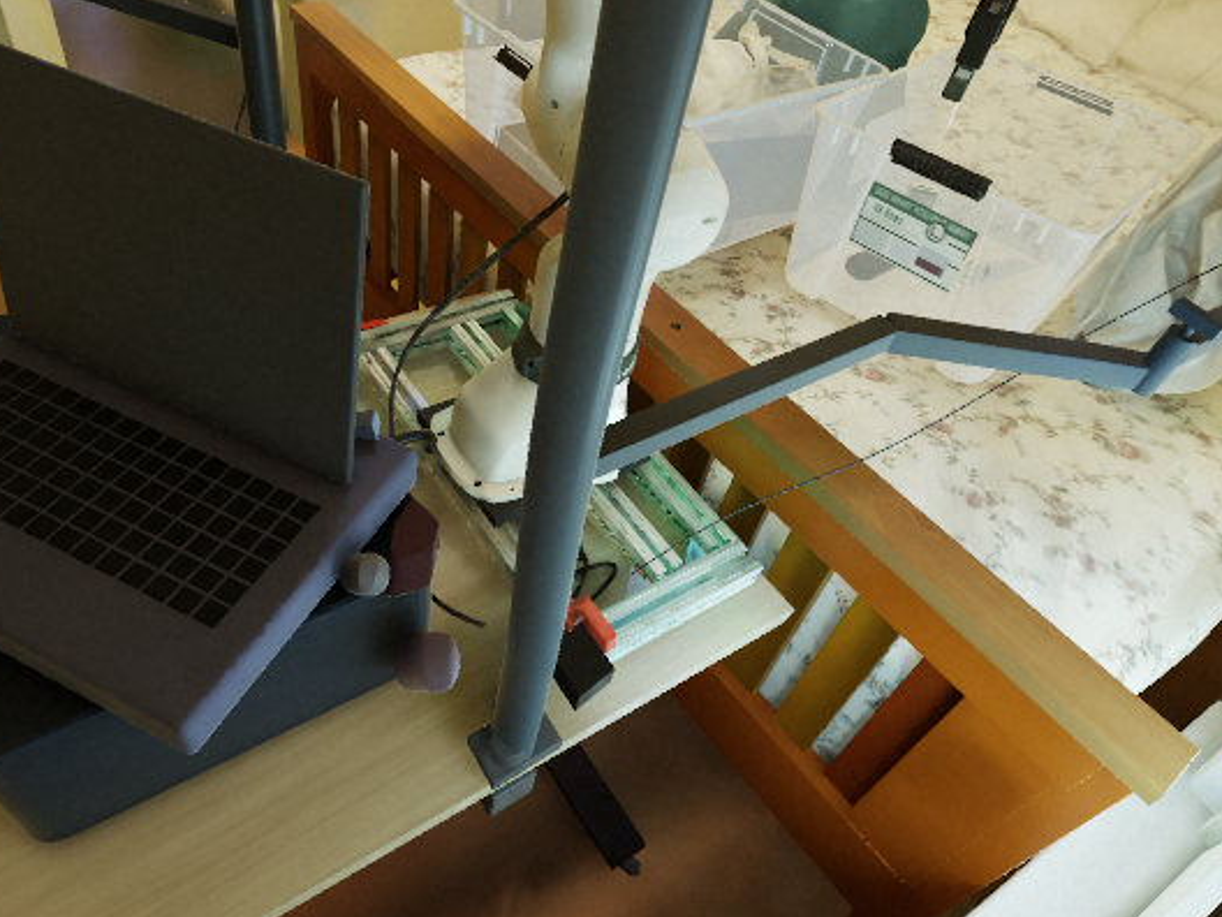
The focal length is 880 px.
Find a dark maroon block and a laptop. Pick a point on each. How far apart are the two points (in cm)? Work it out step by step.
Dark maroon block: at (420, 536), depth: about 67.0 cm
Laptop: at (207, 357), depth: about 64.5 cm
Gap across the image: about 20.2 cm
Depth gap = 67.0 - 64.5 = 2.5 cm
Total distance = sqrt(gap across the image^2 + depth gap^2) = sqrt(20.2^2 + 2.5^2) = 20.4 cm
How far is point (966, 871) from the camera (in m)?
0.93
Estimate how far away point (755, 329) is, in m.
1.22
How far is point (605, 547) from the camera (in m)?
0.95
